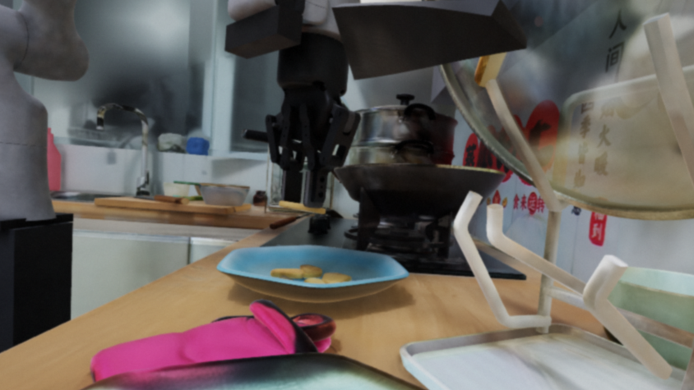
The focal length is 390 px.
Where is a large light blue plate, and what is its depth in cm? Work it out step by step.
Position in the image: (257, 276)
Edges: (223, 274), (409, 274)
Apparent size = 409 - 223 = 186 px
Actual size ~ 18.3 cm
Distance = focal length * actual size / apparent size = 390 * 18.3 / 186 = 38.4 cm
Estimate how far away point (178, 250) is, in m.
1.256
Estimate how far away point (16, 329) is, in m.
0.704
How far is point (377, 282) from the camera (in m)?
0.378
